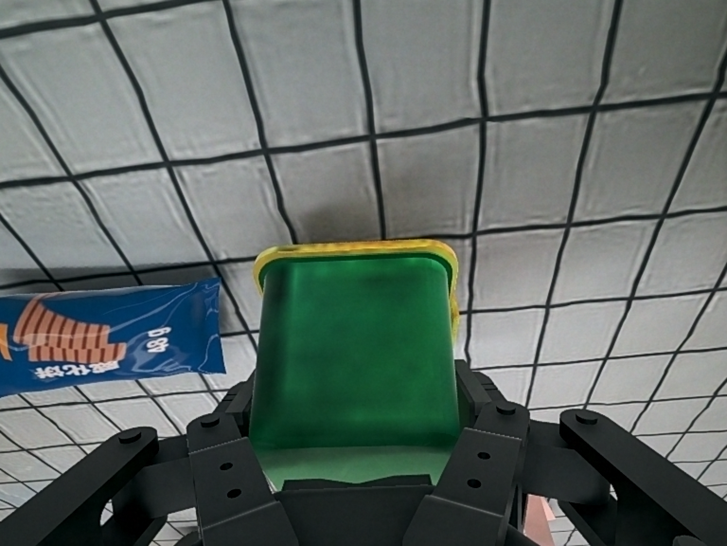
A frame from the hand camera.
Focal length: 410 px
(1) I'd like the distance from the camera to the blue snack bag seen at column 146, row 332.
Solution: Estimated at 16.9 cm.
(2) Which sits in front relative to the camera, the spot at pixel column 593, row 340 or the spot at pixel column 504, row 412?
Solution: That's the spot at pixel column 504, row 412.
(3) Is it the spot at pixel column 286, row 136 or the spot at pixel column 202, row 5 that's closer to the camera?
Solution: The spot at pixel column 202, row 5 is in front.
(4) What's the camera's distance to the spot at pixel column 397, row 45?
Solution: That's 12.6 cm.
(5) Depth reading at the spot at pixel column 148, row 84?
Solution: 13.3 cm.
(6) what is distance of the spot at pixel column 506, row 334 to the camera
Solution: Close to 21.2 cm.
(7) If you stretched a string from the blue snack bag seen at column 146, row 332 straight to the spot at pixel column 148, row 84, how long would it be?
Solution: 9.6 cm or so.
